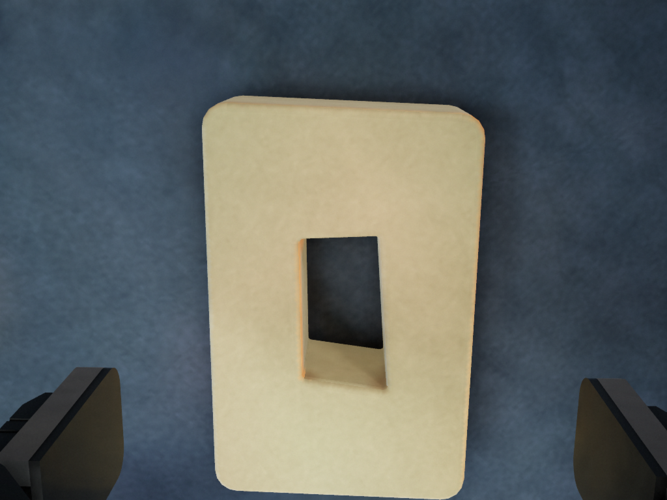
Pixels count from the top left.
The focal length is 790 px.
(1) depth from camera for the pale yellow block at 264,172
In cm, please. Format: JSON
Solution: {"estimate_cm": 18.9}
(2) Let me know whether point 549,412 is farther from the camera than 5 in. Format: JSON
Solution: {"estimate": true}
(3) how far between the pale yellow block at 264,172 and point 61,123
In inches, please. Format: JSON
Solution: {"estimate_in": 2.7}
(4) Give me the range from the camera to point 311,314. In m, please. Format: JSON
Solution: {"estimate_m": 0.230}
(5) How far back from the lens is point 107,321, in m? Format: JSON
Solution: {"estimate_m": 0.232}
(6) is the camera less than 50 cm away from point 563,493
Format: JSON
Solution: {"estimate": true}
